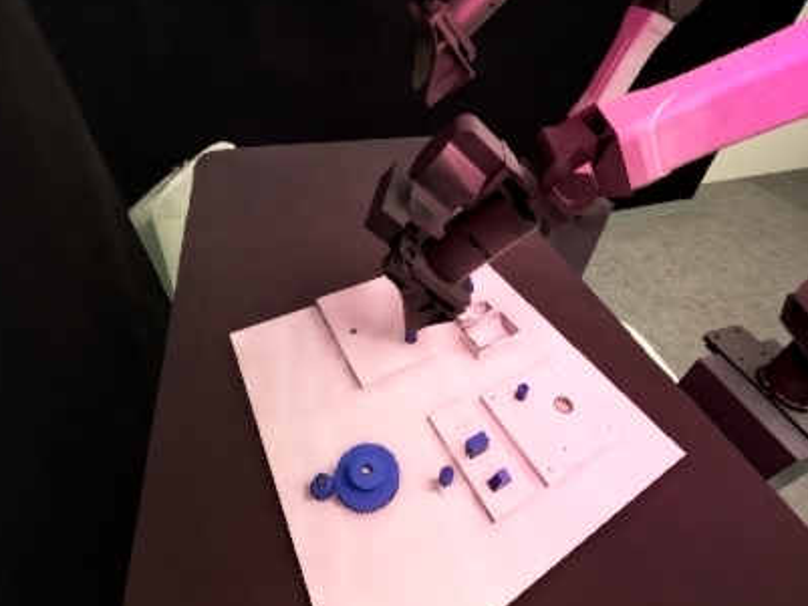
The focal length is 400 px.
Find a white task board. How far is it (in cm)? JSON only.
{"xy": [446, 562], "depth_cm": 34.4}
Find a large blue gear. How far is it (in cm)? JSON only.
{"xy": [351, 486], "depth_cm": 37.6}
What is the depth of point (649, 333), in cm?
173.0
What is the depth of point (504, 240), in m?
0.36
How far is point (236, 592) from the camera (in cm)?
32.4
